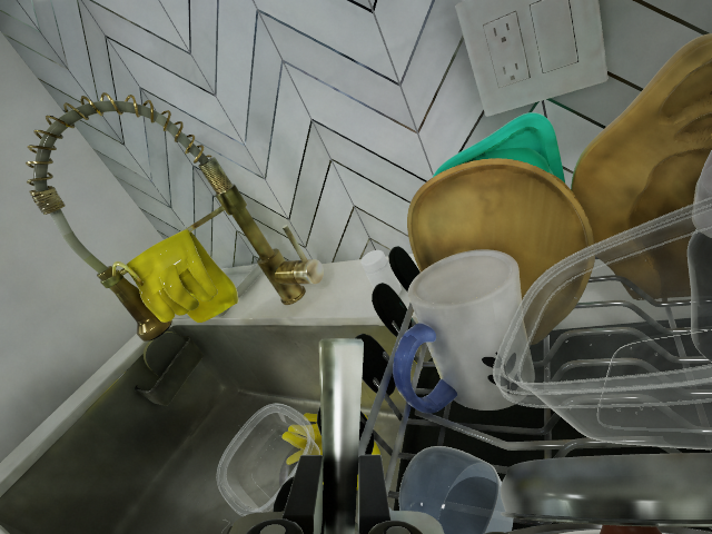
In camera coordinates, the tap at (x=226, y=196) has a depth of 61 cm.
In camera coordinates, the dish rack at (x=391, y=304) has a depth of 38 cm.
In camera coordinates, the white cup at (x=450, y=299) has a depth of 29 cm.
